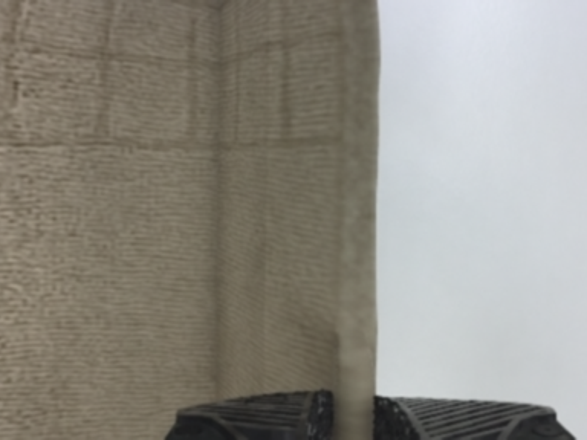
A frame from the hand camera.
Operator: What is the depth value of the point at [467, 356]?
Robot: 30.0 centimeters
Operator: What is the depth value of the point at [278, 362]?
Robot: 18.7 centimeters
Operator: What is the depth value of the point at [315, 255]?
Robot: 17.8 centimeters
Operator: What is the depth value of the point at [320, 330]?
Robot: 16.7 centimeters
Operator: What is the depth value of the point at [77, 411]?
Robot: 21.8 centimeters
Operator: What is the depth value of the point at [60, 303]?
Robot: 21.5 centimeters
